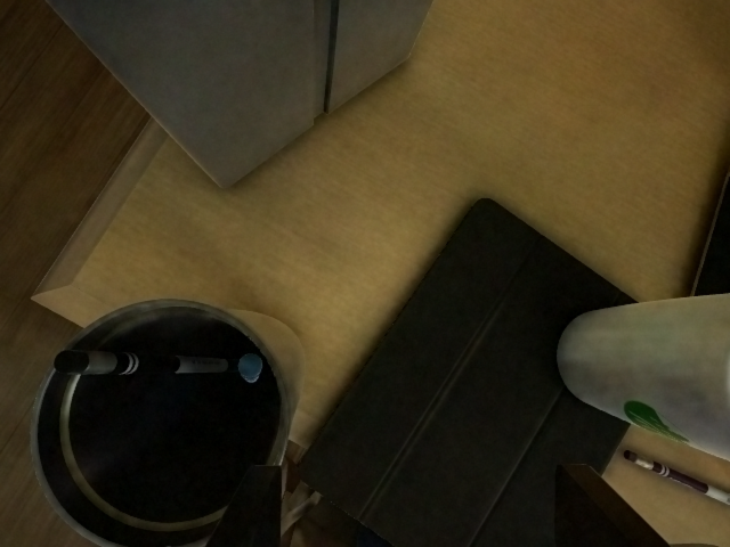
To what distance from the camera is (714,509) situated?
0.347 meters

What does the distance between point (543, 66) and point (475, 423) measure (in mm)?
300

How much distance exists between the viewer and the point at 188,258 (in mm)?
332

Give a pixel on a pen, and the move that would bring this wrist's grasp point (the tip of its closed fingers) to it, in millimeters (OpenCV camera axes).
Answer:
(83, 357), offset (-98, -30, 27)

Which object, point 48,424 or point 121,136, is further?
point 121,136

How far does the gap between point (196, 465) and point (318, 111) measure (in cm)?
25.9

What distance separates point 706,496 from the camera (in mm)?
348

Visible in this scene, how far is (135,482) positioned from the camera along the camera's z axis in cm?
16.5

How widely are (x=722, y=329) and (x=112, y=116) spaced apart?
1286mm

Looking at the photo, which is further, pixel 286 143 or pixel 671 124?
pixel 671 124

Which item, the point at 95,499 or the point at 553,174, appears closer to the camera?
the point at 95,499

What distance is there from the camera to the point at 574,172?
0.368 meters

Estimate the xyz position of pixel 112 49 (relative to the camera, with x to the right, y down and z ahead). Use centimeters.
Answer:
(-8.5, -7.6, 14.9)

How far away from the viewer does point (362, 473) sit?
1.031 ft

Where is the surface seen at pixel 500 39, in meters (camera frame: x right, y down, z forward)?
(0.115, -0.199, 0.375)

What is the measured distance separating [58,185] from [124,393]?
114.1 centimetres

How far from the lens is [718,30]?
39.5cm

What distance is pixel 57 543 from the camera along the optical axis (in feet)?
3.277
